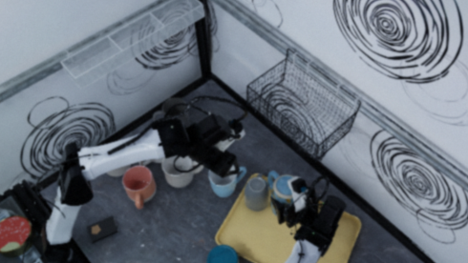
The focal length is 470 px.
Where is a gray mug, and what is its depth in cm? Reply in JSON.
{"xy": [259, 187], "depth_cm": 139.9}
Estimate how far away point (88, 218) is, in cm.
142.9
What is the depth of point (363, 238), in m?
1.42
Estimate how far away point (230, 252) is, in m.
1.30
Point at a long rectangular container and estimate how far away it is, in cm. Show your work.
Location: (105, 51)
Edges: (69, 76), (201, 2)
Apparent size = sqrt((201 - 69)**2 + (76 - 2)**2) = 151 px
True size ~ 45.1 cm
Distance from the camera = focal length * true size / apparent size = 470 * 45.1 / 151 = 140.4 cm
